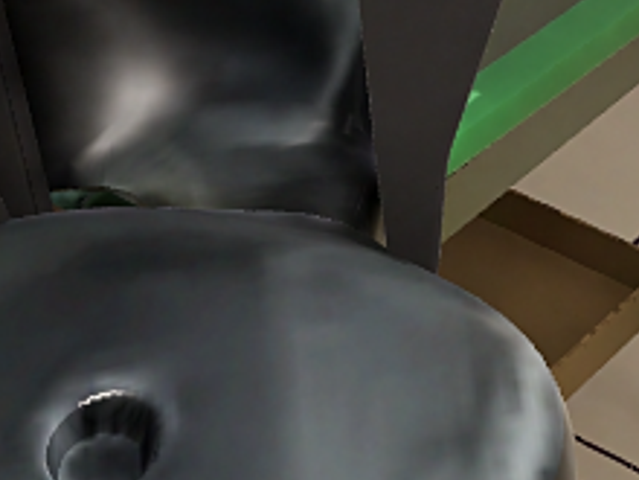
[request] What's the length of the vector from the spot at pixel [573, 62] to the spot at pixel [344, 458]? Measure in millimeters. Just the number.
[reply] 1152
[request] What depth would a depth sensor at the camera report for the spot at pixel [62, 426]? Measure in millimeters. Just the number.
[reply] 189
[request] Estimate the camera's range to the spot at pixel [535, 205]. Measure in millimeters. Just the number.
[reply] 1799
[request] Find the distance between the spot at pixel [254, 388] and the camera. Measure in millimeters. Just the number.
[reply] 188
[request] Estimate the distance between the camera and the spot at pixel [573, 62]. Measure in millimeters. Just the number.
[reply] 1313
[request] Is the spot at pixel [344, 458] in excess of 420 mm from the lens? Answer yes or no.
[reply] No.
[request] Camera-to-spot at pixel [59, 289] range? Measure in millimeters. Just the number.
[reply] 198
